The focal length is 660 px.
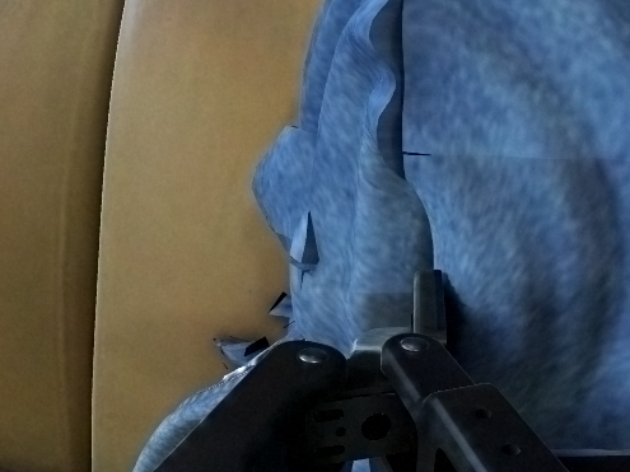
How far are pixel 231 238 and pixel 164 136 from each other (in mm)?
84

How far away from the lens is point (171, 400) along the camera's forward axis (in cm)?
49.4

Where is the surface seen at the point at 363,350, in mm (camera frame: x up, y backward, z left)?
(-23, -128, -9)

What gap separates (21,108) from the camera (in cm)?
46.0

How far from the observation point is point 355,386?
0.377ft

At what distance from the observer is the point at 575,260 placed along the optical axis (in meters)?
0.139

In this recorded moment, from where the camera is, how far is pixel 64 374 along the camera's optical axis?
52.1cm

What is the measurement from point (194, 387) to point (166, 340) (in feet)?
0.135

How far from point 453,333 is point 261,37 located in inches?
12.51

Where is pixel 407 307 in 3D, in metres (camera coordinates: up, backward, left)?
(-0.023, -0.207, -0.029)

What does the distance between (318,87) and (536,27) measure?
0.130m

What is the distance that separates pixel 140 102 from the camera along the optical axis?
0.445 m

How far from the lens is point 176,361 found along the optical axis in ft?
1.589

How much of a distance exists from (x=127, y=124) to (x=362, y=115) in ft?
0.976

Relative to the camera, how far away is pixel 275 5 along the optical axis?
41.8cm

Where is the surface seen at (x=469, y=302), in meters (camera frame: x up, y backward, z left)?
(-0.015, -0.147, -0.035)

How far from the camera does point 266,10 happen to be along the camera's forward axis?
41.9cm
